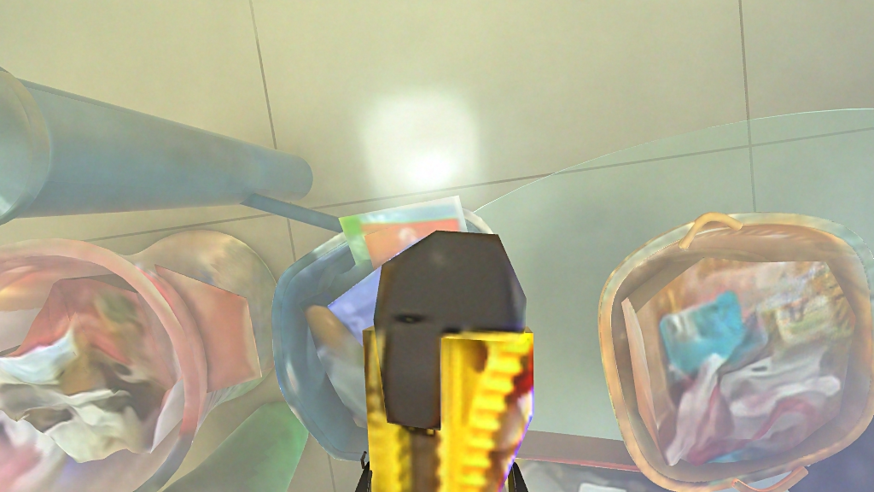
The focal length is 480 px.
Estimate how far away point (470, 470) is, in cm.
10.2
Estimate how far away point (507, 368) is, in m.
0.099
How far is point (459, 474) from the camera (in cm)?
10.2
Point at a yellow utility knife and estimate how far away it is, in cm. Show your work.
Location: (468, 438)
Opposite edges: (363, 362), (533, 359)
Span in the image = √((533 − 363)² + (362 − 359)²) = 170 px
Real span ≈ 3.6 cm
Distance from the camera = focal length × real span / span in the image = 480 × 3.6 / 170 = 10.2 cm
